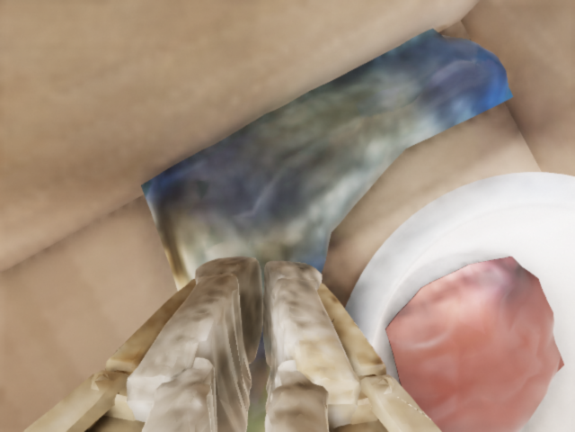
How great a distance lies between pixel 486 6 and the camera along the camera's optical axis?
0.486ft

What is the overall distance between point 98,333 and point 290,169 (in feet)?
0.34

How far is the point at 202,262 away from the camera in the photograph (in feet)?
0.41

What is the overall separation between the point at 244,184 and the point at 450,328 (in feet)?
0.32

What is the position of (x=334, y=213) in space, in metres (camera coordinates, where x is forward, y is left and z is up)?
(0.132, -0.017, 0.001)

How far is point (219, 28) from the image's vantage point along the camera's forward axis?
0.217ft

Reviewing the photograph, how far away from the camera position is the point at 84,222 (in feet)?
0.46

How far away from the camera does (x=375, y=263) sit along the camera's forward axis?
110mm

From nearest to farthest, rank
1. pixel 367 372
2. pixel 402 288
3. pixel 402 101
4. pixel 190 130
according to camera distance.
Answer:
1. pixel 367 372
2. pixel 190 130
3. pixel 402 101
4. pixel 402 288

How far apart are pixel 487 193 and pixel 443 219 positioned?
0.02 m

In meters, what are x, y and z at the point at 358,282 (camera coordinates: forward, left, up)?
(0.110, -0.022, -0.020)

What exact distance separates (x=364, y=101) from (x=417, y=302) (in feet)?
0.27

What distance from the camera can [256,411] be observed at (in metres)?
0.12

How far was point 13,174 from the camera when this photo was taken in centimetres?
7.5

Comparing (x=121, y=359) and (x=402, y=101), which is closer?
(x=121, y=359)

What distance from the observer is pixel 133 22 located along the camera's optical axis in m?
0.05

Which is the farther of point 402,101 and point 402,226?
point 402,101
